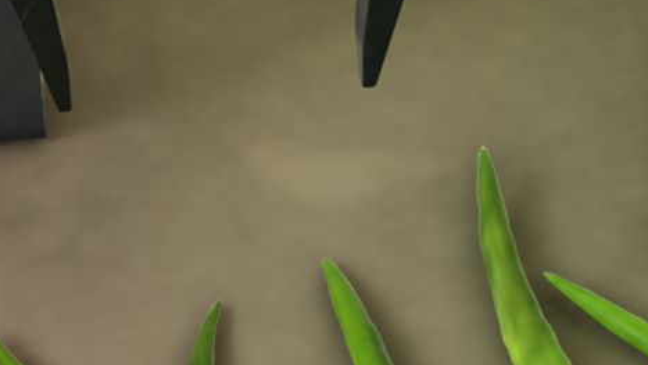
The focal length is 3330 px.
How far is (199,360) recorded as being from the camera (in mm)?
1179

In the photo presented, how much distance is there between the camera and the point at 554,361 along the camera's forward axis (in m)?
1.161

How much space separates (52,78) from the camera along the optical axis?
3.212 feet

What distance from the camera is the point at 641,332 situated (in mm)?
1183

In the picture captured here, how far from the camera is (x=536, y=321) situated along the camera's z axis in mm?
1180

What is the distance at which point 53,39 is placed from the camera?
3.188ft

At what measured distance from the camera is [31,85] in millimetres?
1289

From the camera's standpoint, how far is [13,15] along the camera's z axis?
4.165ft

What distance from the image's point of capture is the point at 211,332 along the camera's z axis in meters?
1.197
